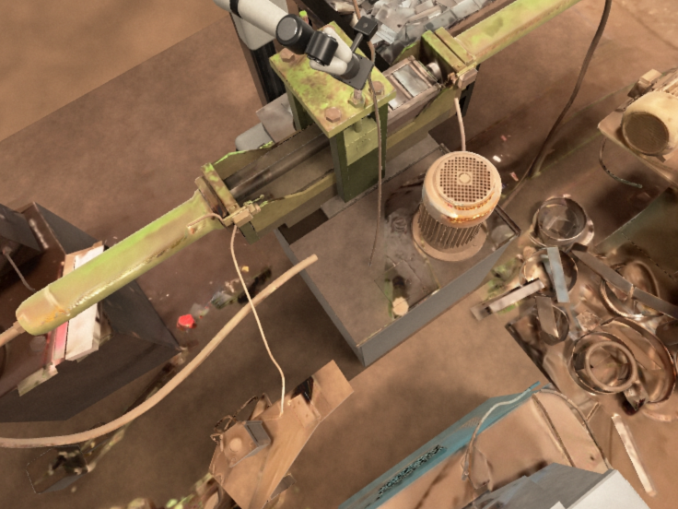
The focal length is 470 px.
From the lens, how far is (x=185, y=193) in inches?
98.34

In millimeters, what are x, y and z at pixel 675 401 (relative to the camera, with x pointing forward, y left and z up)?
(1984, -1422, -621)

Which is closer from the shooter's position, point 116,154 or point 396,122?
point 396,122

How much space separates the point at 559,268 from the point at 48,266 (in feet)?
6.852

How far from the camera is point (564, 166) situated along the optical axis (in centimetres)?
239.1

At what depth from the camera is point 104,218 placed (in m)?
2.483

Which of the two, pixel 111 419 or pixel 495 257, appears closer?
pixel 495 257

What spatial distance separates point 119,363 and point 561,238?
205.0 centimetres

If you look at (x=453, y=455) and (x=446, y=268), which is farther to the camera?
(x=446, y=268)

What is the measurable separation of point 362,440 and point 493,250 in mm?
1017

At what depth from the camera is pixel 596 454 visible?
1332mm

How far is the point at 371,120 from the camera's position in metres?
1.353

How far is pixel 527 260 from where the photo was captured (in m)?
2.150

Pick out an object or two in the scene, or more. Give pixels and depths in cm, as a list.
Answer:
- scrap metal strip [502, 301]: 212.7 cm
- curved metal band [670, 379]: 197.7 cm
- electric motor [444, 230]: 138.1 cm
- scrap metal ring [631, 316]: 206.2 cm

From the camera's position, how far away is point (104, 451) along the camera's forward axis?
6.853ft

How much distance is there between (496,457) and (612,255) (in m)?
1.296

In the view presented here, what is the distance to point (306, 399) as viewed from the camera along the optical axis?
1580 millimetres

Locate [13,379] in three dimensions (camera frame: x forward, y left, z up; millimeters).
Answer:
(1622, 1105, -424)
